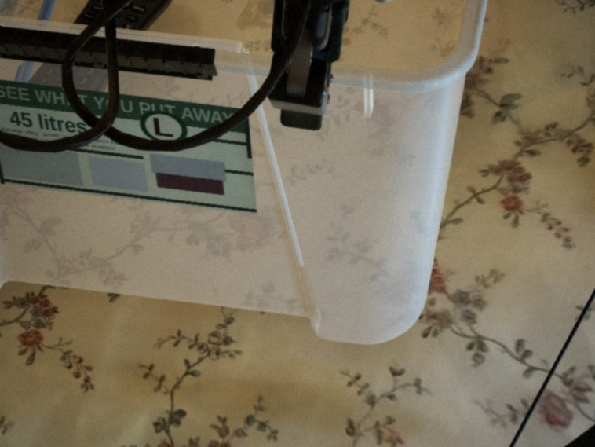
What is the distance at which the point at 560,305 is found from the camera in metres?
1.36

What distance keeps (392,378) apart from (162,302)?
0.16 m

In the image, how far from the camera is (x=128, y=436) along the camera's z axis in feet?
4.33

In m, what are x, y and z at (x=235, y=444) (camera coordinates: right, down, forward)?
(-0.037, 0.134, 1.312)

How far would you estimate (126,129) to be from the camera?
3.986 ft

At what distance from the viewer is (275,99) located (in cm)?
103.6

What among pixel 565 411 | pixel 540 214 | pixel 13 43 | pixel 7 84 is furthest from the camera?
pixel 540 214

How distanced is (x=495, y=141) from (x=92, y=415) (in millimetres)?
340

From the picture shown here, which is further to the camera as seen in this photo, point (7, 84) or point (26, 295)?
point (26, 295)

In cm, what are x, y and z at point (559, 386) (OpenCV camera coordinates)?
(16.0, 10.0, 132.6)

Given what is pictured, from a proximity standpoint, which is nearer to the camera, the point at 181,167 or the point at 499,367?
the point at 181,167

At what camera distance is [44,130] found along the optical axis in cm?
122.9

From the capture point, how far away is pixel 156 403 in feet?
4.37

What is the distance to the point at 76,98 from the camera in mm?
941

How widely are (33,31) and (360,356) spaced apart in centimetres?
34.2

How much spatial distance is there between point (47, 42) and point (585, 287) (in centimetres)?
42.6

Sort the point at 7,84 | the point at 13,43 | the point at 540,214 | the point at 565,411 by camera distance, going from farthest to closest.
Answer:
the point at 540,214
the point at 565,411
the point at 7,84
the point at 13,43

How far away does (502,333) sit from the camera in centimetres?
135.0

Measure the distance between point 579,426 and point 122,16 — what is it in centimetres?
44.0

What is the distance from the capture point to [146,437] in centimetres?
132.0

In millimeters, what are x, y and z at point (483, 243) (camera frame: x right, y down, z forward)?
(120, 13, 1398)

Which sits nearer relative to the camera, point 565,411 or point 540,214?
point 565,411

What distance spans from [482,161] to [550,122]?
61 millimetres
